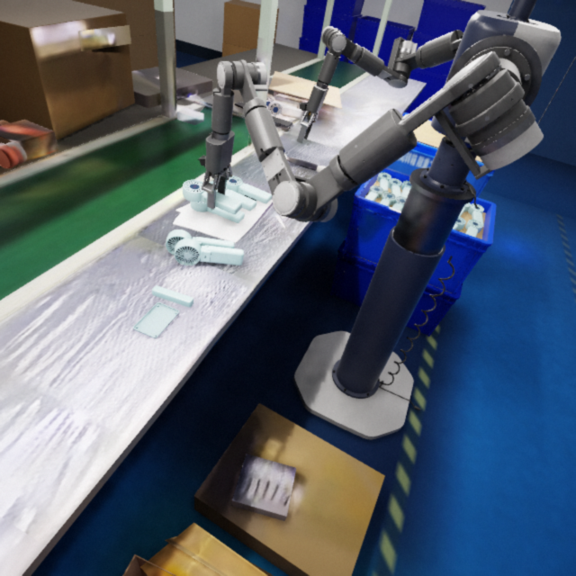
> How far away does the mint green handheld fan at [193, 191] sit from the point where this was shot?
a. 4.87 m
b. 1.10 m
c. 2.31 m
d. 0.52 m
b
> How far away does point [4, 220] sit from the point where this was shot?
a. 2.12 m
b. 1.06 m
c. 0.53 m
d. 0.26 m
b
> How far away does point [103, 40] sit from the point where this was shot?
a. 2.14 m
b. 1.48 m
b
